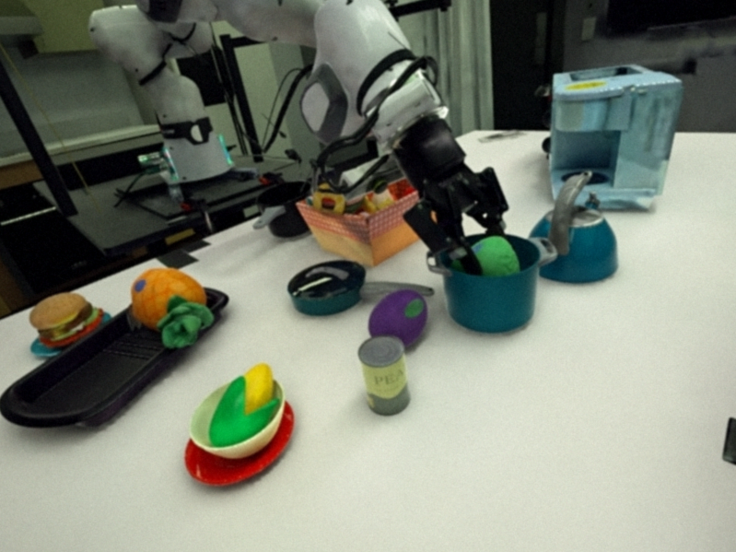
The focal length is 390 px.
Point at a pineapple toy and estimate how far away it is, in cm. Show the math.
Pixel: (155, 294)
Endpoints: (130, 289), (209, 325)
Span in pixels = sqrt((209 - 130)^2 + (325 - 289)^2) = 87 px
Actual span: about 11.6 cm
Distance = focal length * actual span / span in pixels = 390 * 11.6 / 87 = 52.0 cm
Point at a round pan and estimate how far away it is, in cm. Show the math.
Pixel: (310, 281)
Endpoints: (289, 287), (365, 272)
Span in pixels = sqrt((365 - 289)^2 + (287 - 272)^2) = 77 px
Actual span: about 11.0 cm
Distance = focal length * actual span / span in pixels = 390 * 11.0 / 77 = 55.7 cm
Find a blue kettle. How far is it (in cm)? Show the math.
Pixel: (588, 260)
Endpoints: (556, 200), (587, 282)
Span in pixels = sqrt((587 - 556)^2 + (282 - 200)^2) = 88 px
Actual span: about 11.7 cm
Distance = focal length * actual span / span in pixels = 390 * 11.7 / 88 = 51.9 cm
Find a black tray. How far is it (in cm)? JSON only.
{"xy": [94, 381], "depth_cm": 47.4}
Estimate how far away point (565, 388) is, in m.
0.373
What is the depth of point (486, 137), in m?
1.397
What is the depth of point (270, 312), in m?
0.562
